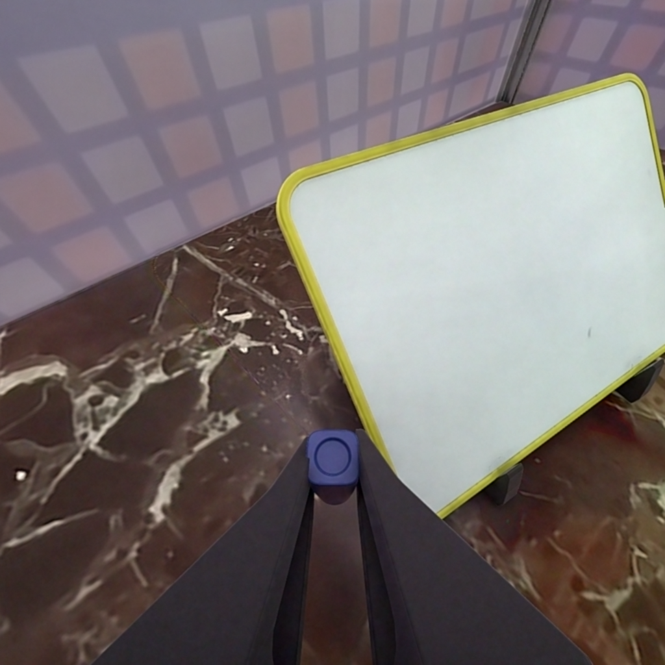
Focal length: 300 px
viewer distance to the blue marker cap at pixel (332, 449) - 0.092 m
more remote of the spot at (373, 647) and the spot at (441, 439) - the spot at (441, 439)
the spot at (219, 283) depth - 0.340 m
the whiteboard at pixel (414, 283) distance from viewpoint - 0.171 m
